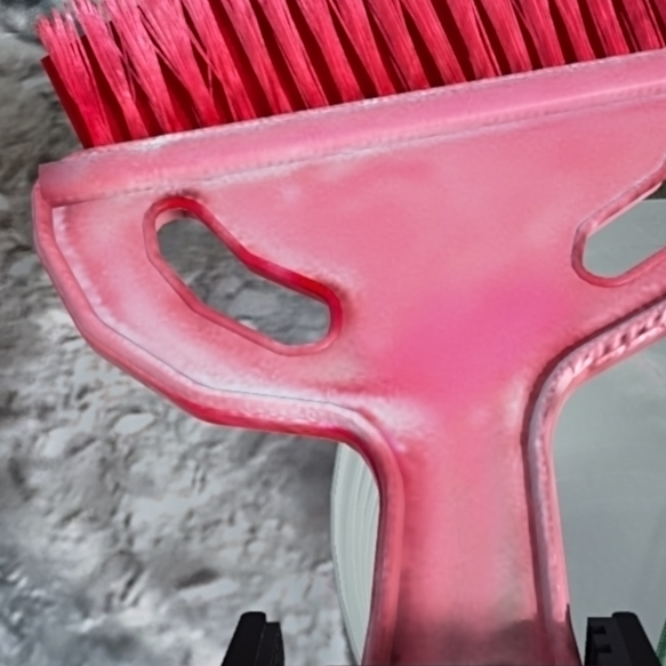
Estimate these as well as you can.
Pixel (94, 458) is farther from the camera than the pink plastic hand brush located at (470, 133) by 7.3 in.
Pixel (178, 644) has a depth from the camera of 12.6 in.
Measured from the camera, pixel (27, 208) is 17.2 in away.
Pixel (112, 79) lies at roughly 7.5 in from the camera.
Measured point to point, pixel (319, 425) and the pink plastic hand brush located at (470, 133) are 2.7 in apart.
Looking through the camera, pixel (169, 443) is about 14.3 in away.
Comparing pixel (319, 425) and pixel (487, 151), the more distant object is pixel (487, 151).
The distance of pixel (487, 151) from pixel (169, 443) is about 8.9 in.
